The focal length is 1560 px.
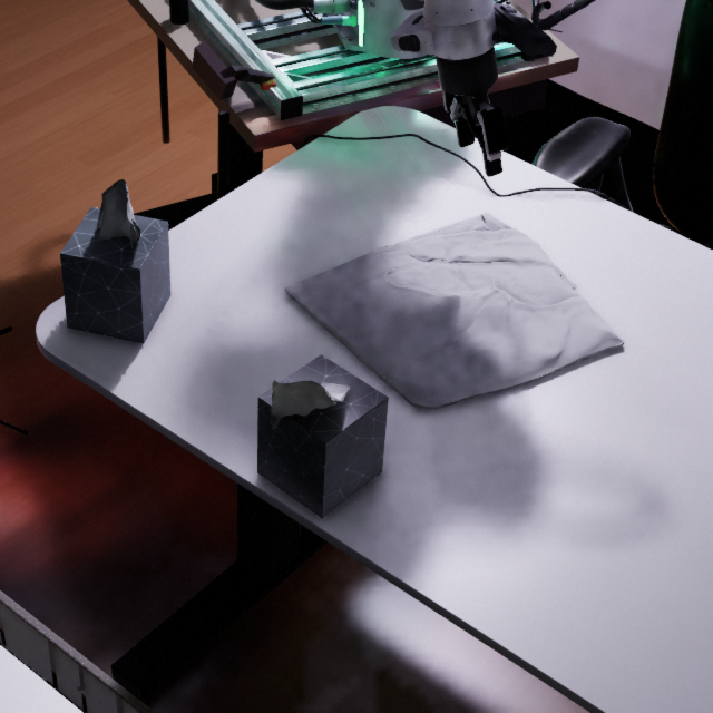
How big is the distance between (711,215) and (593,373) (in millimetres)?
798

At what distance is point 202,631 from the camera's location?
2.580 m

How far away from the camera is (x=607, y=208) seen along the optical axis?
2324mm

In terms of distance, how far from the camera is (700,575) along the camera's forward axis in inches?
70.35

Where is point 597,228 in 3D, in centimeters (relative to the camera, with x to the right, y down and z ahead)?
(35.2, -18.6, 228.4)

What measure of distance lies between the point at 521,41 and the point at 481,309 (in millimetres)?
366

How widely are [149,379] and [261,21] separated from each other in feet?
2.815

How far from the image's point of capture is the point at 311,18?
252.4 centimetres

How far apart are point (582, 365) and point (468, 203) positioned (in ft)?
1.247

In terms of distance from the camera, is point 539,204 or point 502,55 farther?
point 502,55

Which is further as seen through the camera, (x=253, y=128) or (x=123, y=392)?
(x=253, y=128)

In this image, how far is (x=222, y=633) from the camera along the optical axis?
260.9 centimetres

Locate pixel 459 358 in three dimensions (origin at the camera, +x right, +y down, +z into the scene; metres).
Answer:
(0.133, 0.002, 2.021)

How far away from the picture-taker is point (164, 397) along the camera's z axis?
1.968 metres

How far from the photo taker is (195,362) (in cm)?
202.0

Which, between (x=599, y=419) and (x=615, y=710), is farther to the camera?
(x=599, y=419)

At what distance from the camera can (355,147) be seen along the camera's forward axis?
241.4 centimetres

